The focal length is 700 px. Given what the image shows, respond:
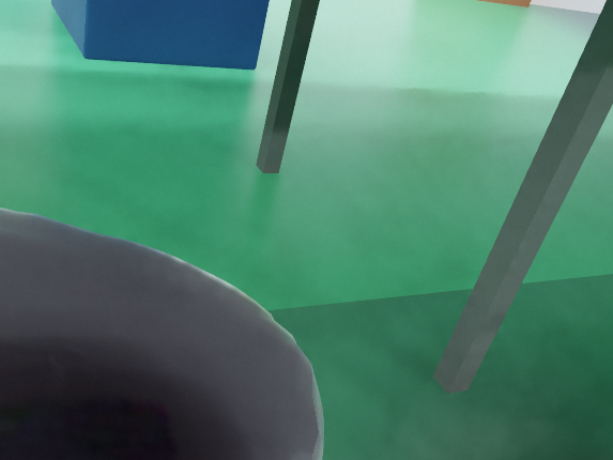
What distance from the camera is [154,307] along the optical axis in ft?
0.93

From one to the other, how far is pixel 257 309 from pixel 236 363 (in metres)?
0.05

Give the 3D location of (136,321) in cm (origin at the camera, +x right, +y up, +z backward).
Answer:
(-6.7, -3.6, -27.1)

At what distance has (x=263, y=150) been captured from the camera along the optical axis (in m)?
1.57

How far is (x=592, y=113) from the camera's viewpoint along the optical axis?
857 mm

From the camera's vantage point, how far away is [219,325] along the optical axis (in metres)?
0.29

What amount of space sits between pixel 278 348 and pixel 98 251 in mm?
92

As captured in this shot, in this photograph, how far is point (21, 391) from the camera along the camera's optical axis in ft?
0.70

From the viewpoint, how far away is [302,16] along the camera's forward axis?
4.667 feet

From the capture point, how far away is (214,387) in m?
0.26

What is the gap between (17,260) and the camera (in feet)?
0.93

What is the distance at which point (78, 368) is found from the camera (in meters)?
0.23

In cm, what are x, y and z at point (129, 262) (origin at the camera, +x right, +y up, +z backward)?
(-8.0, -1.5, -31.1)

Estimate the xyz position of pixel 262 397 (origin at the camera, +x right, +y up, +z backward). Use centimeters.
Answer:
(-1.7, -6.5, -26.7)

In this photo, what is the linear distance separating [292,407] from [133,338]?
69 millimetres

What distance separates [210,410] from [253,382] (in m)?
0.03
